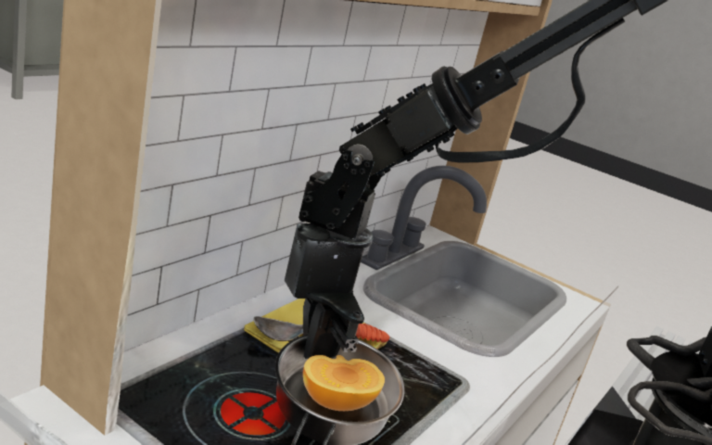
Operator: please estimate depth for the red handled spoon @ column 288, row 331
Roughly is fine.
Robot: The distance from the camera to the red handled spoon @ column 288, row 331 is 26 inches.
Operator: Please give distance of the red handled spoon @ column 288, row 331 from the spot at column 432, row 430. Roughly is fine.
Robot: A string stretched from the red handled spoon @ column 288, row 331 to the spot at column 432, row 430 would measure 6 inches.
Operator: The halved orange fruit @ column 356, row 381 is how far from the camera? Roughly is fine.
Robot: Along the camera's viewing axis, the halved orange fruit @ column 356, row 381 is 21 inches out.
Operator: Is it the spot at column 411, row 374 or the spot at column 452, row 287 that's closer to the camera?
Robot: Looking at the spot at column 411, row 374 and the spot at column 452, row 287, what sits nearer the lens is the spot at column 411, row 374.
